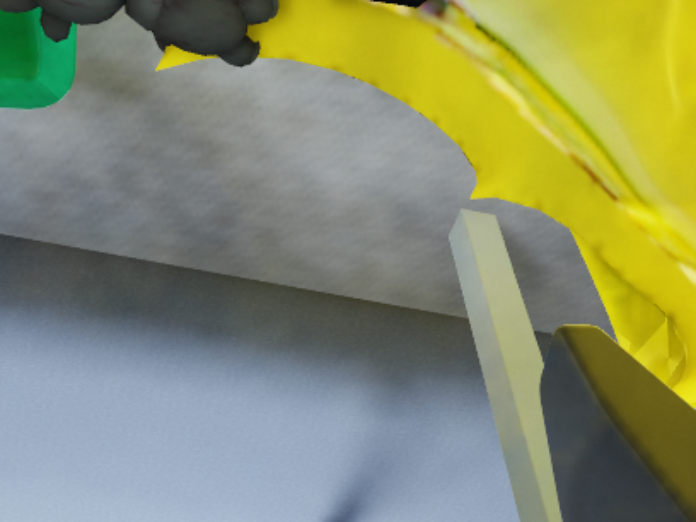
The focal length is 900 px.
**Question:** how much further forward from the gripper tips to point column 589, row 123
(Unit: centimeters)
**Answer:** approximately 34.1 cm

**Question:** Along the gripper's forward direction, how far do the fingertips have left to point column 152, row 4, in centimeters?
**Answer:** approximately 41.5 cm

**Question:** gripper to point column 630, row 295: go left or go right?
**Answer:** right

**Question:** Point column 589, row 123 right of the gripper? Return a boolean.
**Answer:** true

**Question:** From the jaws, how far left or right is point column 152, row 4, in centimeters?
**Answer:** 5.3 cm to the left

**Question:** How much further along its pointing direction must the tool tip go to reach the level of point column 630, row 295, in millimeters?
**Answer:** approximately 280 mm

